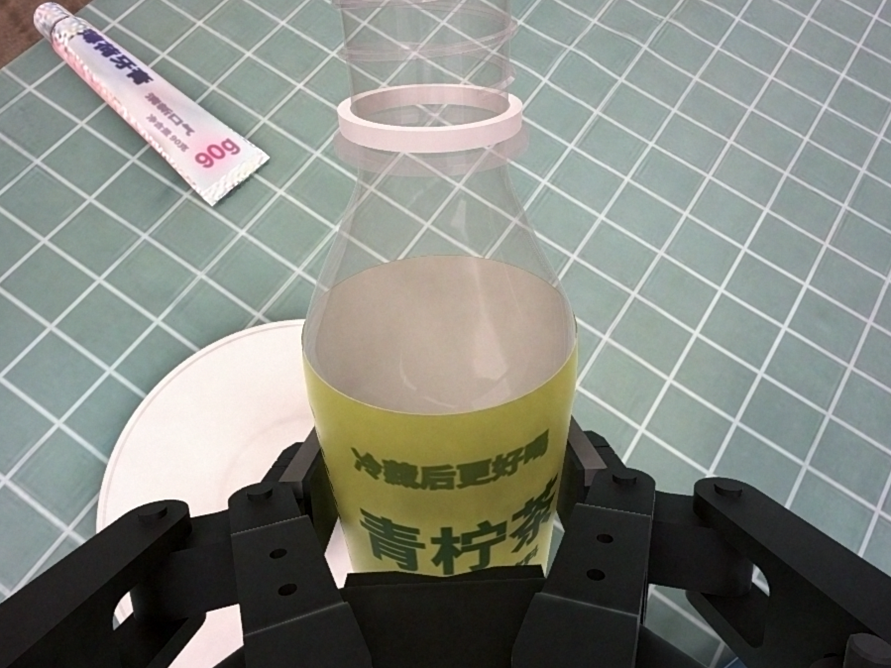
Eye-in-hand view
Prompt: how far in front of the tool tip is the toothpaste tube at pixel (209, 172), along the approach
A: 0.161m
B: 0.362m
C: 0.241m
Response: C

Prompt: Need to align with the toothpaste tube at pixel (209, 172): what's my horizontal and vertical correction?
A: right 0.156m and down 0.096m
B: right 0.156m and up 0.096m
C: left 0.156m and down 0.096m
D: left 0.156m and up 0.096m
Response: D

